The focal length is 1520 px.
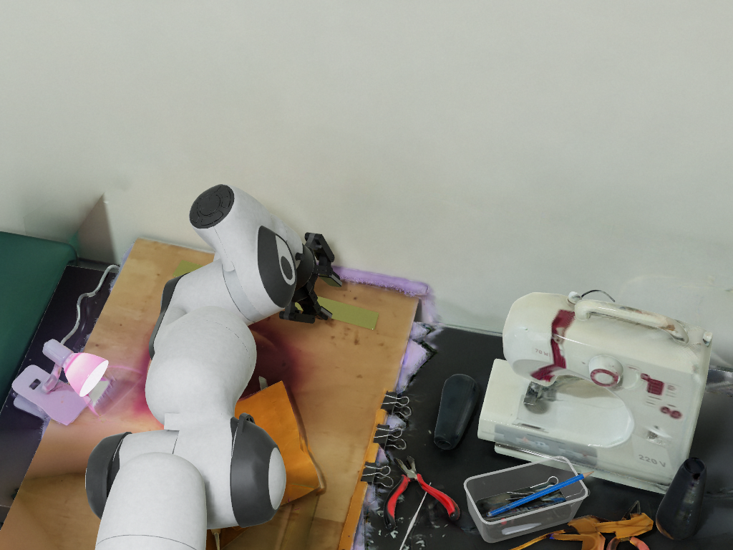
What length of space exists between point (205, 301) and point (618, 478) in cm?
62.0

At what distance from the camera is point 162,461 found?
5.055ft

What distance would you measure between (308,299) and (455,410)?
267 mm

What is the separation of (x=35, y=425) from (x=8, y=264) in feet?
1.106

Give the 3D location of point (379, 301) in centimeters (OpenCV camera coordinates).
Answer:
(1.9, 3.9, 230.1)

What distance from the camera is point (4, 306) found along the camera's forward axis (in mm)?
2305

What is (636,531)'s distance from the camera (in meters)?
2.023

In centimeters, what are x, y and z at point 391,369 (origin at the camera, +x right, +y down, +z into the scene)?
(3.6, 13.7, 220.6)

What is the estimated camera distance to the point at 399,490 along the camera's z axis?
2.069 m

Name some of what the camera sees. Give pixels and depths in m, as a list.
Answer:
- yellow green ruler (341,309): 2.282 m
- blue pencil (544,490): 2.038 m
- white sewing machine (568,416): 2.092 m
- black tapered holder (678,507): 2.005 m
- clear plastic container (498,482): 2.058 m

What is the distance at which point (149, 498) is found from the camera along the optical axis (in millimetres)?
1511

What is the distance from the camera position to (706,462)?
84.36 inches

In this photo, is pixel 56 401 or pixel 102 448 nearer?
pixel 102 448

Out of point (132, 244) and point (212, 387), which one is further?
point (132, 244)

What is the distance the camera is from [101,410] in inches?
83.80

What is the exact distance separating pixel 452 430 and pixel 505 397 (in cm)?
8.8

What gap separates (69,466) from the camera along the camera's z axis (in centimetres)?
205.9

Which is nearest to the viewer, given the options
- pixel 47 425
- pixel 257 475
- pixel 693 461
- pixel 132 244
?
pixel 257 475
